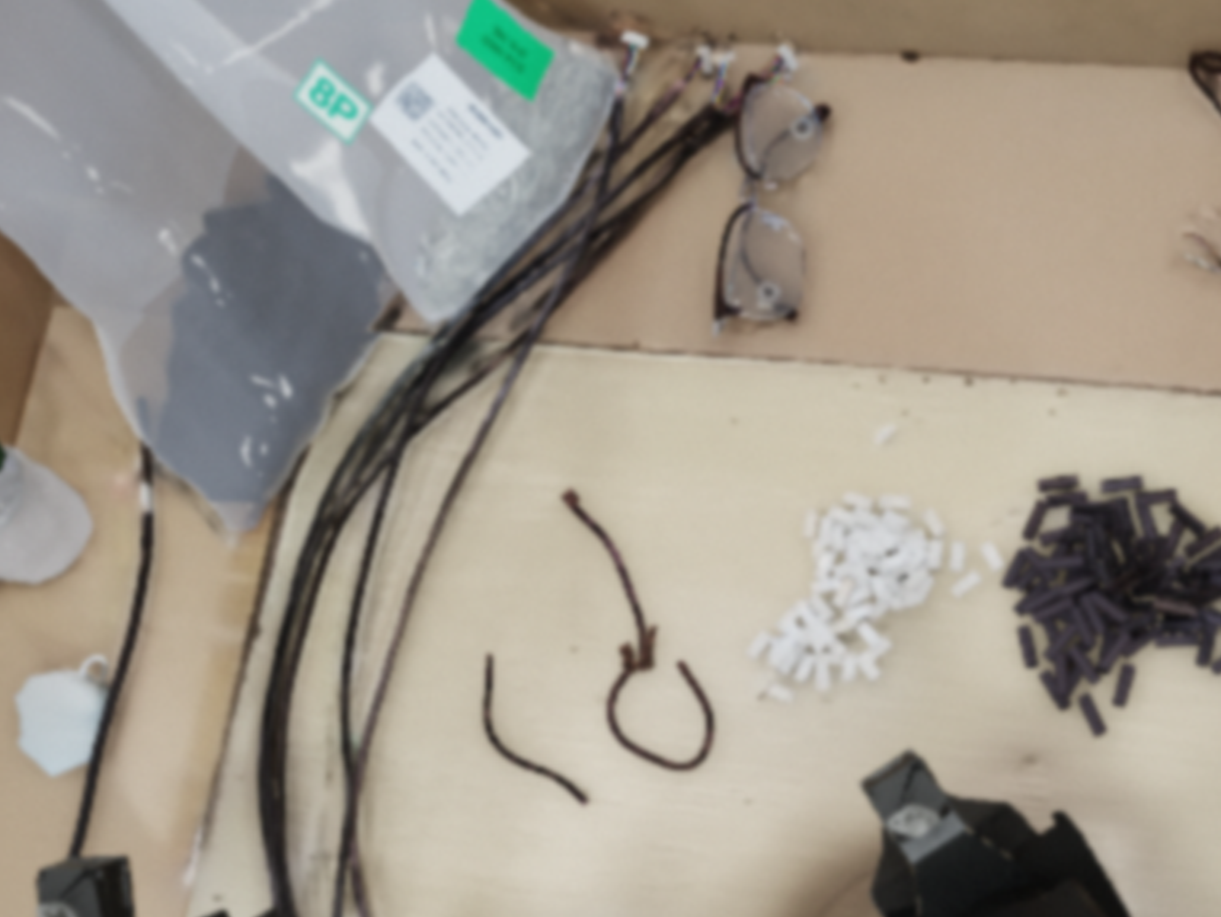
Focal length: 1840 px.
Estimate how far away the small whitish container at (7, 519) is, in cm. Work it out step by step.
Actual span ≈ 7.1 cm
Edges: (0, 577), (16, 447)
Span in pixels = √((16 - 0)² + (577 - 447)²) = 131 px
Depth = focal length · actual span / span in pixels = 1840 · 7.1 / 131 = 99.7 cm
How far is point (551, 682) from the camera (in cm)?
94.1
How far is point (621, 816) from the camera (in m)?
0.916
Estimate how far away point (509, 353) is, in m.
0.976
